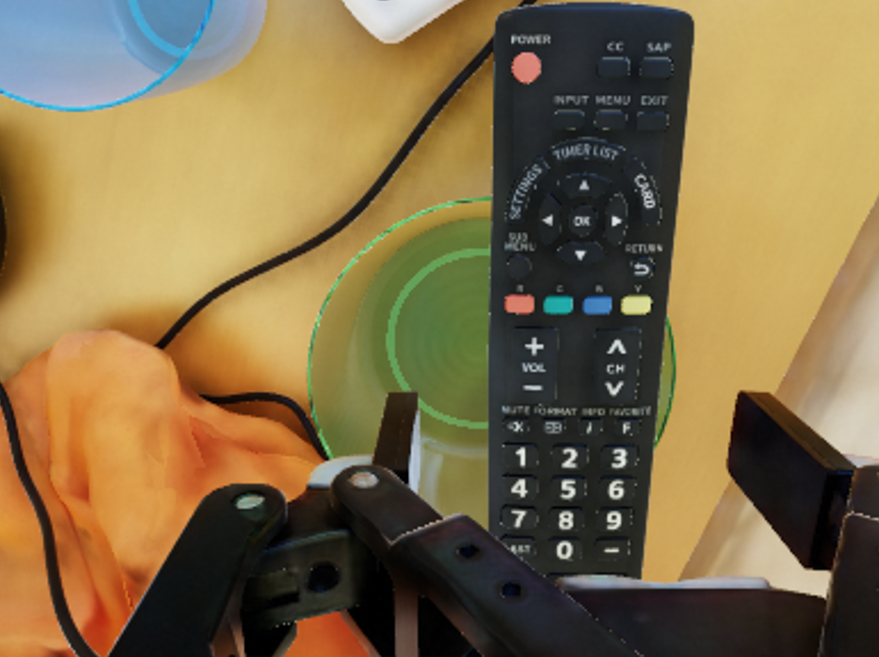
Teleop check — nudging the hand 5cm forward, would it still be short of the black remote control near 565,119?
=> Nope.
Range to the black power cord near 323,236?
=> 23.8cm.
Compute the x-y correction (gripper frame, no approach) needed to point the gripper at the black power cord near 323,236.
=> 7.3cm left / 2.9cm up.
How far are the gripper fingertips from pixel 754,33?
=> 15.4cm.
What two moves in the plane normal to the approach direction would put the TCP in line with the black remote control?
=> 0.0cm left / 7.0cm up.
